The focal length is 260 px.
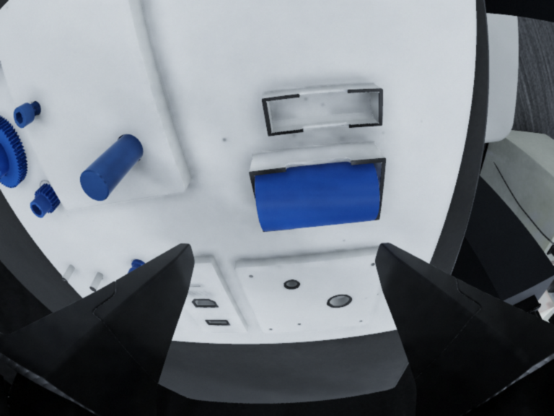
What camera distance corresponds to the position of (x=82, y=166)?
12.6 centimetres

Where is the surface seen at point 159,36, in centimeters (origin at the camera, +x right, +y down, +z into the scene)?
(-5.7, -8.2, 9.8)

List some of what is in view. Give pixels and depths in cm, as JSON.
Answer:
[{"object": "large blue cylinder", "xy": [350, 187], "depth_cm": 11.6}, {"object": "small blue gear", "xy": [44, 204], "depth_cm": 14.3}, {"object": "small blue fastener", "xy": [28, 115], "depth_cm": 9.2}, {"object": "blue peg", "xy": [97, 182], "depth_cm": 9.1}]

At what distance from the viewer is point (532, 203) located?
24.40 inches

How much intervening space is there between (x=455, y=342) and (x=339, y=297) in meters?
0.176

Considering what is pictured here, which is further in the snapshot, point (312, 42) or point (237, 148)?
point (237, 148)

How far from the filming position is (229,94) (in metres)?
0.119

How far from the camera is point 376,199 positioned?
0.380 feet

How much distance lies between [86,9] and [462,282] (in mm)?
182

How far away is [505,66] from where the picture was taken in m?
0.486

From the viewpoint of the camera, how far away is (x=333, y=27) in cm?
9.7

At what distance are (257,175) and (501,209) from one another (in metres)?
0.530

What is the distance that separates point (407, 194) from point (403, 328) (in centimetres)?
10.0

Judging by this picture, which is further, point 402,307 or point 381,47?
point 381,47

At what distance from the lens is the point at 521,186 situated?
674 millimetres

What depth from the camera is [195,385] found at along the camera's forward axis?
1.602 feet

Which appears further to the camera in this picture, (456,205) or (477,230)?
(477,230)

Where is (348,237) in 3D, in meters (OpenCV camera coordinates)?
(0.049, 0.020, 0.175)
